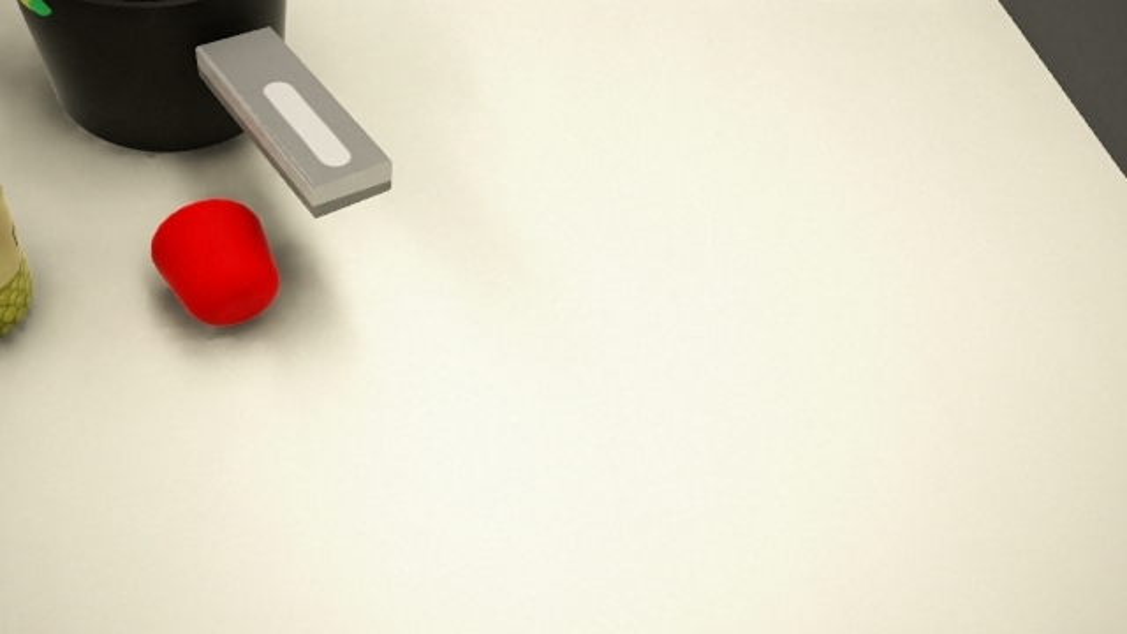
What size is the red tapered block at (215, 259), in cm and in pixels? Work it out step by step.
Real size ≈ 4.0 cm
Opposite edges: (188, 204), (246, 321)
Apparent size = √((246 - 188)² + (321 - 204)²) = 131 px
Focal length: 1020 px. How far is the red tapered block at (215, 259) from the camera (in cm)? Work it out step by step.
Distance = focal length · real size / apparent size = 1020 · 4.0 / 131 = 31.1 cm
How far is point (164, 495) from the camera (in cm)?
29.3
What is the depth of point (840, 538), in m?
0.32
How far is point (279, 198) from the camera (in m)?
0.37
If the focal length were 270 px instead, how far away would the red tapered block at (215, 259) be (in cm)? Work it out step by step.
Distance = focal length · real size / apparent size = 270 · 4.0 / 131 = 8.2 cm
